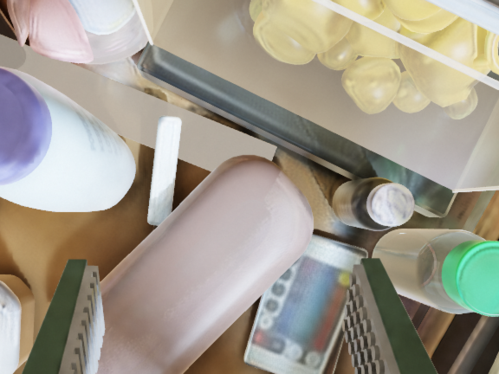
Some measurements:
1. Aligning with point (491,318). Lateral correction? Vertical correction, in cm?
14.9 cm to the right and 12.5 cm down
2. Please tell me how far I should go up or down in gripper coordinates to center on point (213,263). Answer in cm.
9.9 cm down
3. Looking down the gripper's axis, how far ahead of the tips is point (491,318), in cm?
12.1 cm
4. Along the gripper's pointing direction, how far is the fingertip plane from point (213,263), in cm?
13.4 cm
